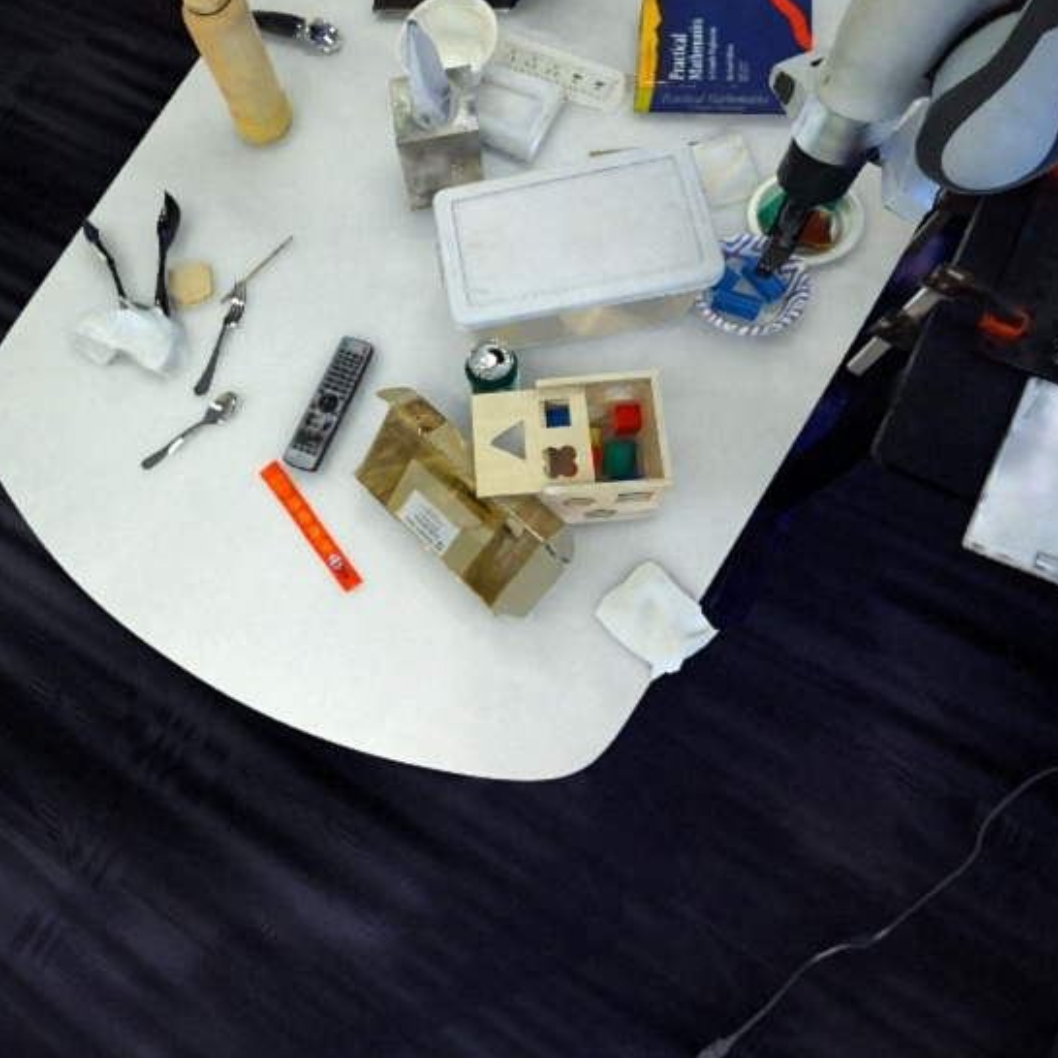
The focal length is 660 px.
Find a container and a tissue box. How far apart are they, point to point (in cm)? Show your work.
Container: at (652, 212), depth: about 81.0 cm
Tissue box: at (421, 119), depth: about 88.0 cm
Offset in the image plane: about 32.8 cm
Depth offset = 88.0 - 81.0 = 7.0 cm
Total distance = sqrt(offset in the image plane^2 + depth offset^2) = sqrt(32.8^2 + 7.0^2) = 33.5 cm
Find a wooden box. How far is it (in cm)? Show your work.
Position in the image: (588, 502)
Opposite edges: (474, 459), (668, 442)
Apparent size = sqrt((668 - 474)^2 + (459 - 442)^2) = 195 px
Physical size: about 21.3 cm
Distance = focal length * physical size / apparent size = 660 * 21.3 / 195 = 72.1 cm
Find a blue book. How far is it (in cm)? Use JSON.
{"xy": [760, 28], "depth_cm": 95.3}
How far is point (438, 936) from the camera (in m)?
1.42
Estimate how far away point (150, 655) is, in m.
1.65
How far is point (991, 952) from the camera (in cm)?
130.6
